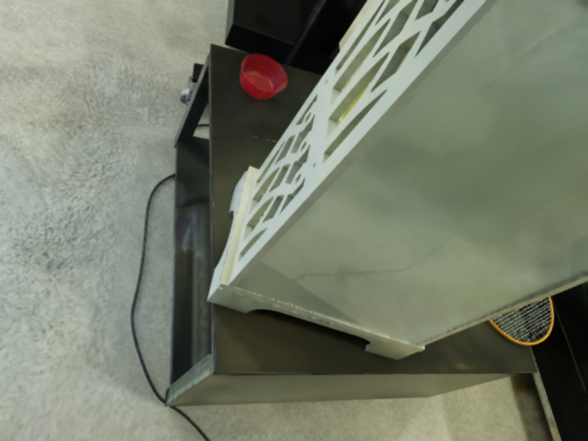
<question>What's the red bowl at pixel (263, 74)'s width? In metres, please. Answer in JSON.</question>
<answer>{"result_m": 0.12}</answer>
